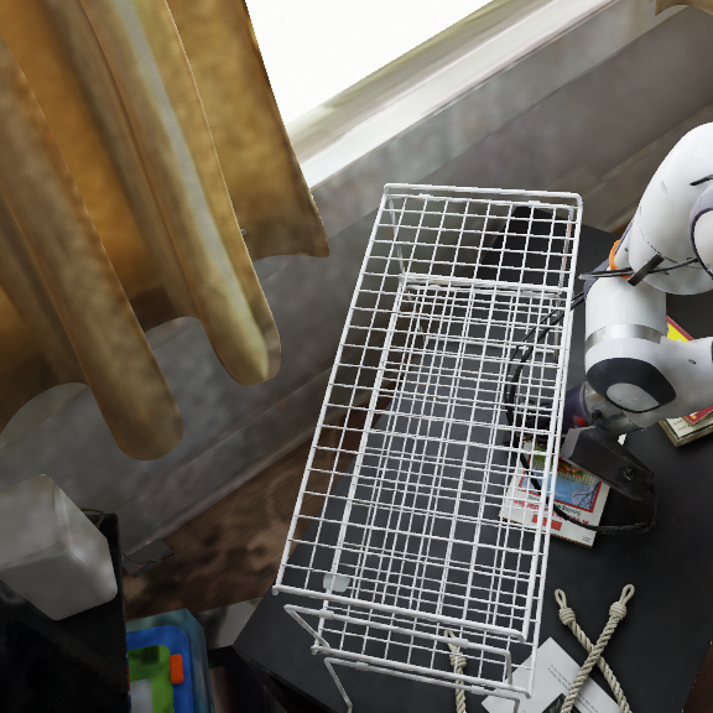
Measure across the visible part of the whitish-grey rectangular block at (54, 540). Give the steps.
Real span ≈ 13.6 cm
Endpoints: (7, 584), (84, 514)
Span in pixels = √((84 - 7)² + (584 - 514)²) = 104 px
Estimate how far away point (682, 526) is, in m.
1.280
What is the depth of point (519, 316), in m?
1.515
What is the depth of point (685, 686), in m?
1.168
